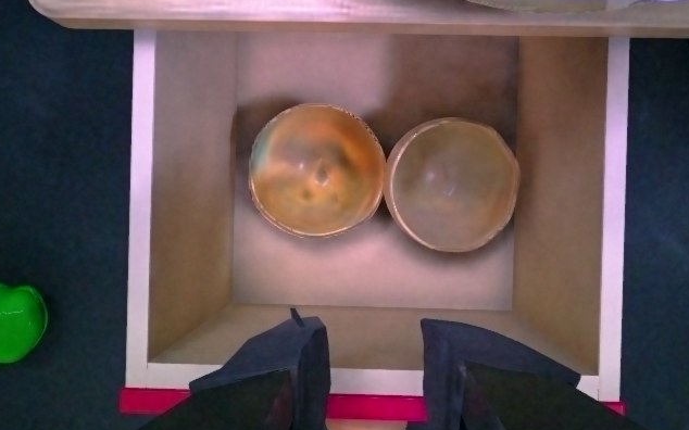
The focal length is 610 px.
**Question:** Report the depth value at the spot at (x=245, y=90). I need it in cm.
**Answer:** 22.1 cm

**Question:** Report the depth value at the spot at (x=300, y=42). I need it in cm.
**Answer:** 22.0 cm

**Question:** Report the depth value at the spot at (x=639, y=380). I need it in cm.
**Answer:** 23.3 cm

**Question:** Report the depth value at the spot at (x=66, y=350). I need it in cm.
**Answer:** 24.2 cm

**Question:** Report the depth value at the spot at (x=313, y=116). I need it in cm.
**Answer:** 20.8 cm

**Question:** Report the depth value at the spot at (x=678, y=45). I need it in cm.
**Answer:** 23.0 cm

